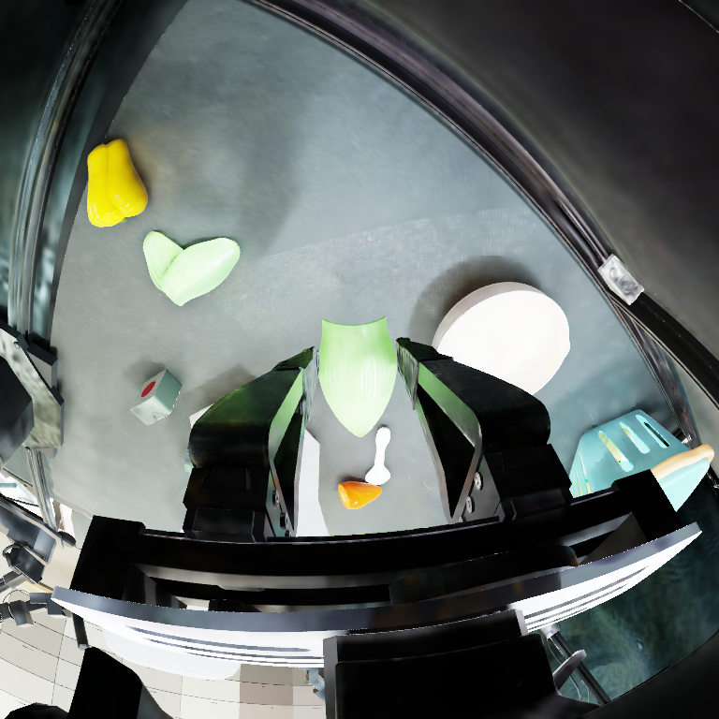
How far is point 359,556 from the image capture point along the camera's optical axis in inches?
2.51

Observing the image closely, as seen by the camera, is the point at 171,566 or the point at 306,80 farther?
the point at 306,80

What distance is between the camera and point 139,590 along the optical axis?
0.057 metres

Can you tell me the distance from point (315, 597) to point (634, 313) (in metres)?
0.276

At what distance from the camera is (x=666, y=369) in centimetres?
30.8

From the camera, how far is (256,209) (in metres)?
0.212

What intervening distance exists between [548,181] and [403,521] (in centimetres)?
46.1

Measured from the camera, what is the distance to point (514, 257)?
244 millimetres

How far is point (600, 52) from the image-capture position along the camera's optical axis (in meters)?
0.054

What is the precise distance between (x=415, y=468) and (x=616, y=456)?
0.875 ft

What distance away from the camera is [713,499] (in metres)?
0.417

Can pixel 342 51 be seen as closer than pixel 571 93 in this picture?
No

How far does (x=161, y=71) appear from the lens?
0.473 feet

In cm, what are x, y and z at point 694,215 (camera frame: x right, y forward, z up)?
(12.1, 8.0, 5.2)

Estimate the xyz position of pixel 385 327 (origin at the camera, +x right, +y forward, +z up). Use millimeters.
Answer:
(11, 147, 13)

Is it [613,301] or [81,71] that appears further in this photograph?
[613,301]

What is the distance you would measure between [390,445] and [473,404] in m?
0.286

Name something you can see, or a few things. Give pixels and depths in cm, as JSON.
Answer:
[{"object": "husk leaf", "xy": [367, 385], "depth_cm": 15.2}, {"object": "green toy vegetable", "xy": [192, 277], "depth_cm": 22.3}, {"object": "small block", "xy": [154, 400], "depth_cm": 25.5}, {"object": "white toy utensil", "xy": [373, 475], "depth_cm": 38.2}]
